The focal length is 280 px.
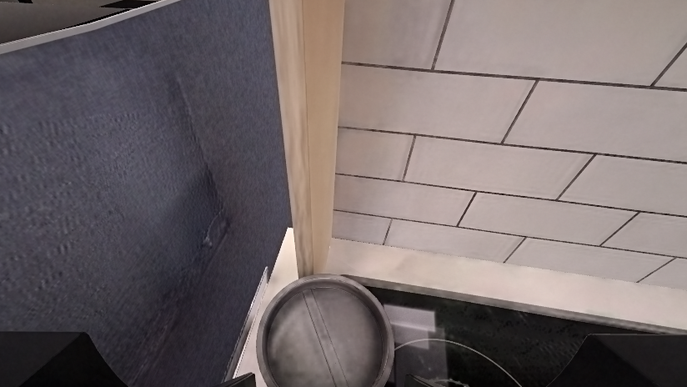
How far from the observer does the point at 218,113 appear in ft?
1.286

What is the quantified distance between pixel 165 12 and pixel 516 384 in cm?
43.3

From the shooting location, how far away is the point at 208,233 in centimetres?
38.3

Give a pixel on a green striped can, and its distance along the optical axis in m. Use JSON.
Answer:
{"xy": [322, 339], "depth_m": 0.137}

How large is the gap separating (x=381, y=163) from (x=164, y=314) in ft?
1.003

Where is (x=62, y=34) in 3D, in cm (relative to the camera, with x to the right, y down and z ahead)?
(-20.0, -11.2, 18.5)

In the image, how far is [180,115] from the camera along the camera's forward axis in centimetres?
31.2

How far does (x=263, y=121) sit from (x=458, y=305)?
481mm

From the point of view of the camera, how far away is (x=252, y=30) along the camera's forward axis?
48.0 cm

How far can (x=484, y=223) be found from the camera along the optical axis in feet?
0.706

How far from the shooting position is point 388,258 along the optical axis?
238 mm

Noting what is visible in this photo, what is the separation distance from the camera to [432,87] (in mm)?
153

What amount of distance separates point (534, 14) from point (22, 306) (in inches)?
13.23

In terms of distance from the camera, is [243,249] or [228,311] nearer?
[228,311]

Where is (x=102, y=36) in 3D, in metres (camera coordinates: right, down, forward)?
(-0.197, -0.127, 0.215)

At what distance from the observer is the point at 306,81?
0.085 m

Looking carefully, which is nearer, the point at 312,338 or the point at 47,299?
the point at 312,338

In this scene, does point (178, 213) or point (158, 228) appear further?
point (178, 213)
